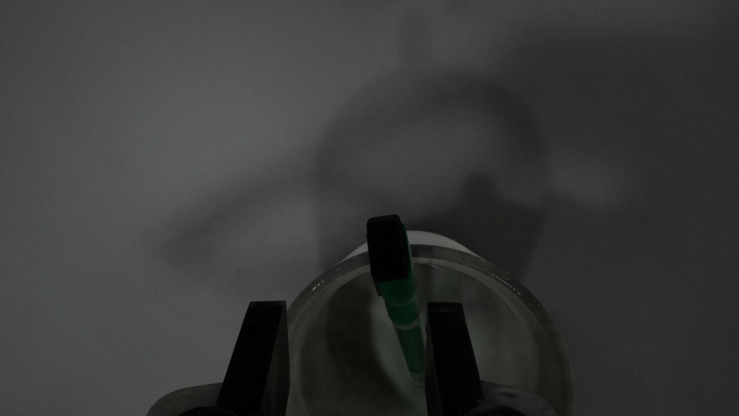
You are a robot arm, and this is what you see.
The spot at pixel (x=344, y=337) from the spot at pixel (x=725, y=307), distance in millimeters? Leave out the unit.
160
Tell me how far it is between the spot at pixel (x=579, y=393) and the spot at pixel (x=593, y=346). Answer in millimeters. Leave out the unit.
22
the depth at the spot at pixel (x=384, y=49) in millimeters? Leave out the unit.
290
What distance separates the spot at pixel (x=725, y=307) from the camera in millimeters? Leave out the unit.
296
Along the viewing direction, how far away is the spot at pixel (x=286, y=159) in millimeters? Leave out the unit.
297
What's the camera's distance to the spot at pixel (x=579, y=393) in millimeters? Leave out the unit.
303
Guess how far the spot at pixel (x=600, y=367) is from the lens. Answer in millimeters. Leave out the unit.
301
